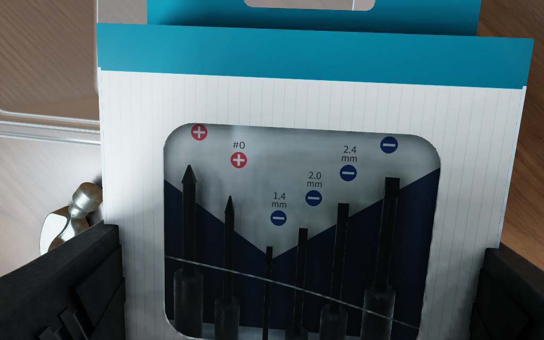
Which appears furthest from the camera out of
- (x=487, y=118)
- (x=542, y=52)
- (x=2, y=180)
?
(x=2, y=180)

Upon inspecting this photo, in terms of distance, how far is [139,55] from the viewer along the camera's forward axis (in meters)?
0.072

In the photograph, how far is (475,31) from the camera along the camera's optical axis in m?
0.086

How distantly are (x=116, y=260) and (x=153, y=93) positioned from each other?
0.034 metres

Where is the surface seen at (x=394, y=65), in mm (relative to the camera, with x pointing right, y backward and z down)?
(22, -69, -19)

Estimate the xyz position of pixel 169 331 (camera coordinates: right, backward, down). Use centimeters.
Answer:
(-2.2, -8.2, 3.4)

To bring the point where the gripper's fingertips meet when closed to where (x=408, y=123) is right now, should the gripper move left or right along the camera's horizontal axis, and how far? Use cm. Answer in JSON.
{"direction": "right", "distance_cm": 1.9}

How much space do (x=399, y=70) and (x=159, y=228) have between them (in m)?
0.055

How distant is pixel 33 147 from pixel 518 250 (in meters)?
0.321

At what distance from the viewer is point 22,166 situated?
26.5 cm

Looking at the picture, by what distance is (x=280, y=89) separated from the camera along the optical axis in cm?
7.1

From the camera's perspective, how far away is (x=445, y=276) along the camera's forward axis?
0.075 meters

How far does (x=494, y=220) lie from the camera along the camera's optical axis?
7.3 cm

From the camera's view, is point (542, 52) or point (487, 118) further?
point (542, 52)

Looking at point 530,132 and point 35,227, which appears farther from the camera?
point 35,227

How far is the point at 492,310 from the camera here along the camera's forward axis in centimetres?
6.9

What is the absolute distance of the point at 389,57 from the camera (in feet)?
0.225

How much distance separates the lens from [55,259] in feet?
0.212

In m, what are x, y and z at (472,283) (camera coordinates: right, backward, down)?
(0.039, -0.075, 0.022)

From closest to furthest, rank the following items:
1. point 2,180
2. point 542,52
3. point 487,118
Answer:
point 487,118, point 542,52, point 2,180

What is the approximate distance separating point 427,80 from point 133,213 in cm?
6.2

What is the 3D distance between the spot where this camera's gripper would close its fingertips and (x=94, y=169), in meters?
0.207

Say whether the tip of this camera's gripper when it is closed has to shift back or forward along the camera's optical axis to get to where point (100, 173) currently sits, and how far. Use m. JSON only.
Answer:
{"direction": "forward", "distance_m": 0.164}

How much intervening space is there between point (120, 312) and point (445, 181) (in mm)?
70

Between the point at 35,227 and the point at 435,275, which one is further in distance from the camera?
the point at 35,227

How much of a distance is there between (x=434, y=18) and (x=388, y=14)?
1.0 centimetres

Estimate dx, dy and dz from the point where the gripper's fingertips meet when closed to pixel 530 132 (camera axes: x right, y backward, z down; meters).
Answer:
(0.145, -0.129, -0.036)
